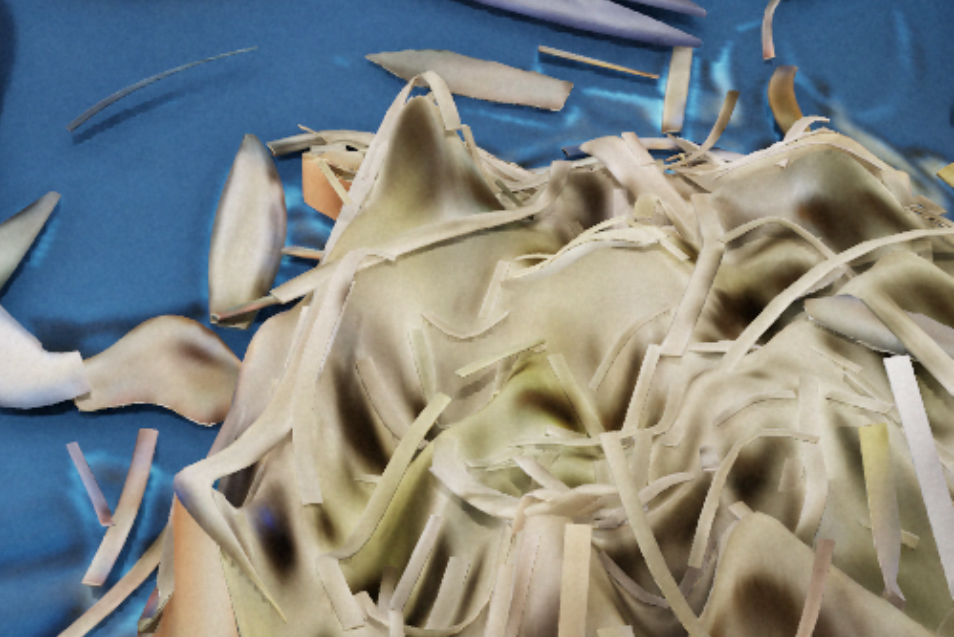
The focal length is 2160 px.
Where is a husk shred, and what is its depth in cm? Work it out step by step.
Position in the image: (245, 272)
Endpoints: (214, 221), (286, 229)
Span in pixels = √((286 − 214)² + (229 − 221)²) = 72 px
Physical span ≈ 1.7 cm
Depth = focal length × physical span / span in pixels = 2160 × 1.7 / 72 = 51.0 cm
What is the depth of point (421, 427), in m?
0.428
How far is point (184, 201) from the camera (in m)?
0.507
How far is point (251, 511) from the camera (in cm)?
40.9
